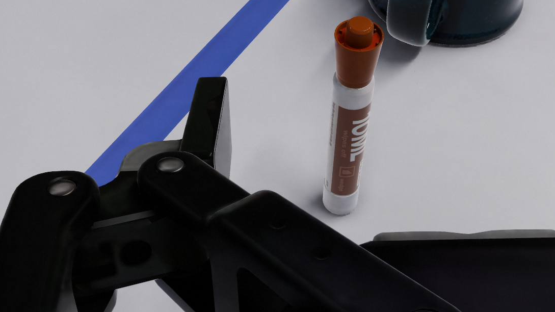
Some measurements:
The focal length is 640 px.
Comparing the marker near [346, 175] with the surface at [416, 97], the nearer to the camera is the marker near [346, 175].
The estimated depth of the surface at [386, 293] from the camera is 8.0 cm.
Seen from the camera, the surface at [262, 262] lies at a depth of 8.8 cm.
